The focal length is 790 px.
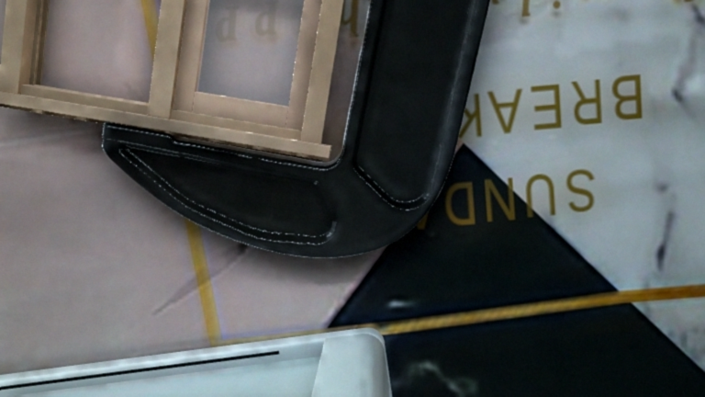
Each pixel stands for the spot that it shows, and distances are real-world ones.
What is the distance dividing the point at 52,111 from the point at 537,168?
201 mm

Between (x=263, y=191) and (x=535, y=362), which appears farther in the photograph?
(x=535, y=362)

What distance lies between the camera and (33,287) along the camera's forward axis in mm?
349

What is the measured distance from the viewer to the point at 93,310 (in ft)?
1.147

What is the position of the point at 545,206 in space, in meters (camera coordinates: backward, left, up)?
(-0.335, -0.083, -0.003)

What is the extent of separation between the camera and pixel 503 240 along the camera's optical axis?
0.338 metres

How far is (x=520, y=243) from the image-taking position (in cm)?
33.8

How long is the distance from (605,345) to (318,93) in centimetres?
16.6

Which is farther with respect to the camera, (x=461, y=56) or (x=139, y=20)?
(x=139, y=20)

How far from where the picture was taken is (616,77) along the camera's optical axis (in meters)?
0.327

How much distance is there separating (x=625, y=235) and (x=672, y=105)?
0.190 ft

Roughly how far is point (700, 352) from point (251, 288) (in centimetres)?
19.8

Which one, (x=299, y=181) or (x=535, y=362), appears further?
(x=535, y=362)

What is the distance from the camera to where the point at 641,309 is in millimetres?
340

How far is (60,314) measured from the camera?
35.1cm

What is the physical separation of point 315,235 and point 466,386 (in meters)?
0.098

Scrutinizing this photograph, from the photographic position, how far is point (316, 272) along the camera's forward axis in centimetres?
34.3

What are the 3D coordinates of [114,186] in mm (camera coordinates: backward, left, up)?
(-341, 104, 5)

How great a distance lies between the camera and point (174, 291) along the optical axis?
13.66 inches

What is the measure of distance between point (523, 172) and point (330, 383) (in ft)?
0.403

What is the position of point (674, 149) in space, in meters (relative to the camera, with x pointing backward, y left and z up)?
(-0.330, -0.135, 0.021)
